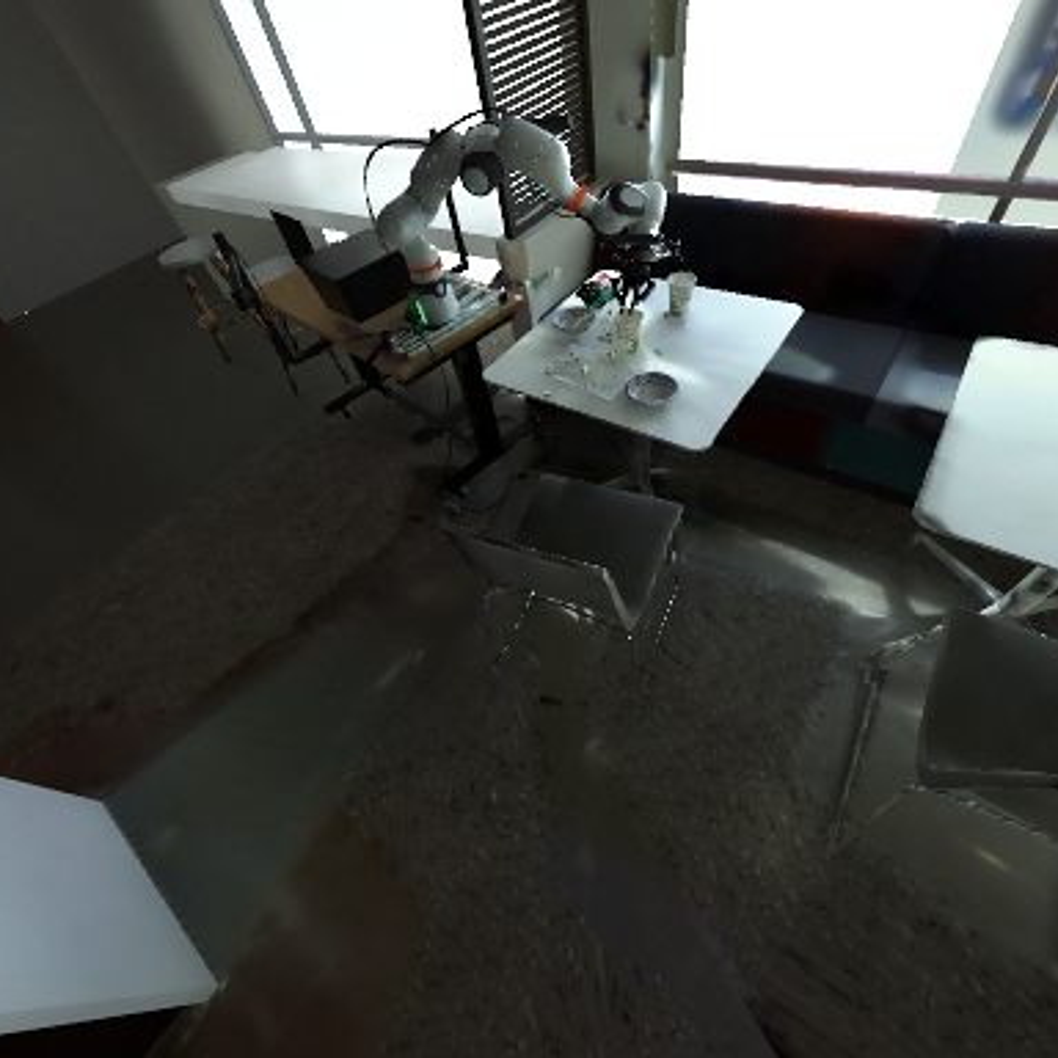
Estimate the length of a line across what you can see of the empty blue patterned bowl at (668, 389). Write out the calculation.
Physical size ≈ 14.9 cm
Edges: (626, 389), (680, 389)
Apparent size = 680 − 626 = 54 px
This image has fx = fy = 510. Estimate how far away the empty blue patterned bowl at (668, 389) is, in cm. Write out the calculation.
Depth = focal length × physical size ÷ apparent size = 510 × 14.9 ÷ 54 = 140.7 cm
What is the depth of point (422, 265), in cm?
165.3
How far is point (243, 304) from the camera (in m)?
1.39
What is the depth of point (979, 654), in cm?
114.8
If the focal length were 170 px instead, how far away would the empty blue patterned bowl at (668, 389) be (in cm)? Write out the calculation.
Depth = focal length × physical size ÷ apparent size = 170 × 14.9 ÷ 54 = 46.9 cm
